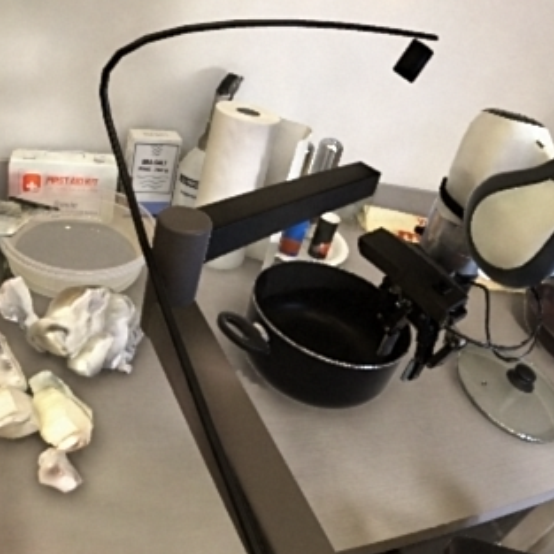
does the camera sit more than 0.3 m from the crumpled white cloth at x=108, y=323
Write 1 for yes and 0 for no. 1
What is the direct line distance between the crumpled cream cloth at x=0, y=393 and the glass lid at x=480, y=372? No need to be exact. 0.76 m.
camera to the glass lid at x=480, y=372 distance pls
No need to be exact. 0.93 m.
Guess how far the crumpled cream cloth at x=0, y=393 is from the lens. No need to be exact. 0.58 m.
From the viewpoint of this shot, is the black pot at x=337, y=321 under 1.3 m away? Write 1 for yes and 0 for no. 1
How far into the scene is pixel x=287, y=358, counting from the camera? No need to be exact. 0.72 m.
